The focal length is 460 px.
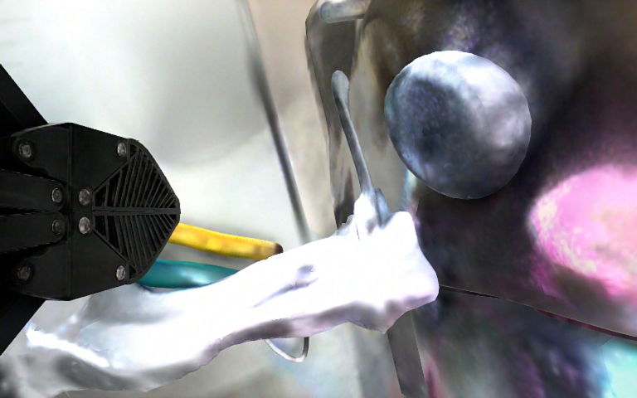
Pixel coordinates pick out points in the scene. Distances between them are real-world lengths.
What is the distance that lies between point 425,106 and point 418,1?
0.137 feet

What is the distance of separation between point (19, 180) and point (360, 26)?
0.156m

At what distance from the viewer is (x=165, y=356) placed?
0.192 metres

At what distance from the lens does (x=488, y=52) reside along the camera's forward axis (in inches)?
5.85

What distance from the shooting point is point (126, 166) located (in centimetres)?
15.1

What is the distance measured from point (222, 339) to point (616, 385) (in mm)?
140

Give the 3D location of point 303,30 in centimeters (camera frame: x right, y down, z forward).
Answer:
(-0.9, -10.0, 27.2)

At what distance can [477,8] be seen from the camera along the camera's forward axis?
0.146m

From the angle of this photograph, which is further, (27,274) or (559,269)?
(559,269)

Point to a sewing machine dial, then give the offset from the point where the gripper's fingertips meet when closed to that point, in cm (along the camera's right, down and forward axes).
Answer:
[429,120], offset (10.7, -3.8, -3.5)

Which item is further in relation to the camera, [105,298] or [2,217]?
[105,298]

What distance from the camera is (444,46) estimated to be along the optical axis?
162 millimetres

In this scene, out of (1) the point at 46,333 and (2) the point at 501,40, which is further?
(1) the point at 46,333

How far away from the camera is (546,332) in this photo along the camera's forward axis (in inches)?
6.12

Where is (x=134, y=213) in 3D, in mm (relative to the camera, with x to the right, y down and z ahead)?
(-62, 5, 154)

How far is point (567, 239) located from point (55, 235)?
13.3cm

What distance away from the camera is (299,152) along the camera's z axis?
0.877 ft

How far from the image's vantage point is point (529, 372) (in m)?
0.167
